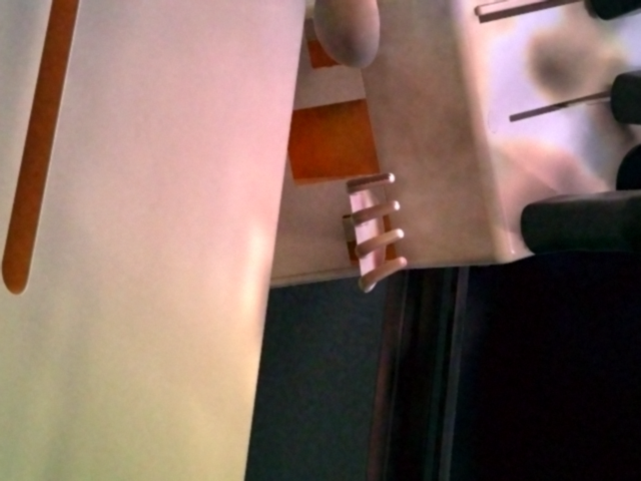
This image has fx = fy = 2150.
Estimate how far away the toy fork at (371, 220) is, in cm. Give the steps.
Actual size ≈ 2.4 cm
Edge pixels: (364, 177), (381, 278)
Apparent size = sqrt((381 - 364)^2 + (278 - 177)^2) = 102 px
Distance from the camera = focal length * actual size / apparent size = 2150 * 2.4 / 102 = 50.6 cm
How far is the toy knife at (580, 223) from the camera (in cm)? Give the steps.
Actual size ≈ 1.4 cm
Edge pixels: (580, 194), (580, 250)
Apparent size = 250 - 194 = 56 px
Distance from the camera = focal length * actual size / apparent size = 2150 * 1.4 / 56 = 53.8 cm
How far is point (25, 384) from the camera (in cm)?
32.0
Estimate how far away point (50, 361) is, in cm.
32.7
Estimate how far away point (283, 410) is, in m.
0.626
